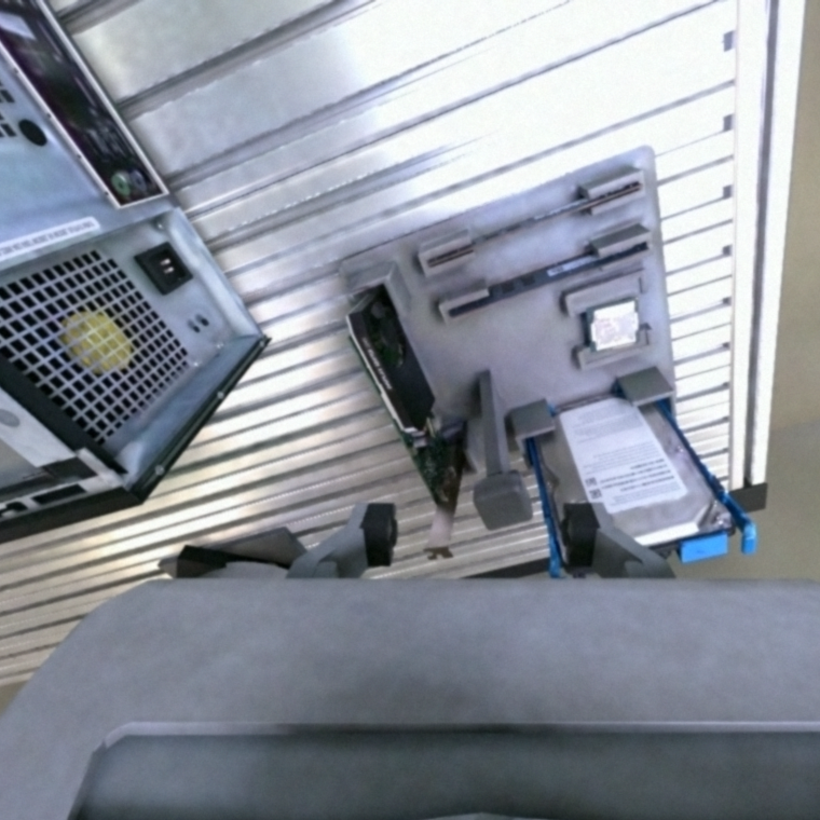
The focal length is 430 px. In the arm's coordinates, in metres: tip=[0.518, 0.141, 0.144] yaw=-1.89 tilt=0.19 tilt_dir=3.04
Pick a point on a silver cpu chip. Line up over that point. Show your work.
Silver cpu chip: pixel (624, 324)
Where the gripper would land: (467, 319)
Offset right in the image ≈ 0.116 m
Offset up in the image ≈ -0.001 m
Image right, in the arm's axes = (cos(yaw), sin(yaw)) = (cos(-1.89), sin(-1.89)) = (-0.314, -0.949)
Image up, in the arm's axes = (-sin(yaw), cos(yaw)) = (0.949, -0.314)
Move = offset right · image right + offset up · image up = 0.116 · (-0.314, -0.949) + (-0.001) · (0.949, -0.314) = (-0.037, -0.110) m
New position = tip + move = (0.518, 0.141) + (-0.037, -0.110) = (0.481, 0.031) m
Length of the move = √((-0.037)² + (-0.110)²) = 0.116 m
Lined up already (within 0.02 m)? 0.116 ≥ 0.02, so no
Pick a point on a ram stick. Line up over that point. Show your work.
Ram stick: pixel (494, 235)
Where the gripper would land: (467, 319)
Offset right in the image ≈ 0.018 m
Offset up in the image ≈ 0.065 m
Image right, in the arm's axes = (cos(yaw), sin(yaw)) = (cos(-1.89), sin(-1.89)) = (-0.314, -0.949)
Image up, in the arm's axes = (-sin(yaw), cos(yaw)) = (0.949, -0.314)
Move = offset right · image right + offset up · image up = 0.018 · (-0.314, -0.949) + 0.065 · (0.949, -0.314) = (0.056, -0.037) m
New position = tip + move = (0.518, 0.141) + (0.056, -0.037) = (0.574, 0.104) m
Length of the move = √(0.056² + (-0.037)²) = 0.067 m
Lined up already (within 0.02 m)? 0.067 ≥ 0.02, so no
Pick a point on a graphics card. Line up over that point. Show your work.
Graphics card: pixel (374, 322)
Where the gripper would land: (467, 319)
Offset right in the image ≈ -0.058 m
Offset up in the image ≈ 0.022 m
Image right, in the arm's axes = (cos(yaw), sin(yaw)) = (cos(-1.89), sin(-1.89)) = (-0.314, -0.949)
Image up, in the arm's axes = (-sin(yaw), cos(yaw)) = (0.949, -0.314)
Move = offset right · image right + offset up · image up = -0.058 · (-0.314, -0.949) + 0.022 · (0.949, -0.314) = (0.039, 0.048) m
New position = tip + move = (0.518, 0.141) + (0.039, 0.048) = (0.557, 0.189) m
Length of the move = √(0.039² + 0.048²) = 0.062 m
Lined up already (within 0.02 m)? 0.062 ≥ 0.02, so no
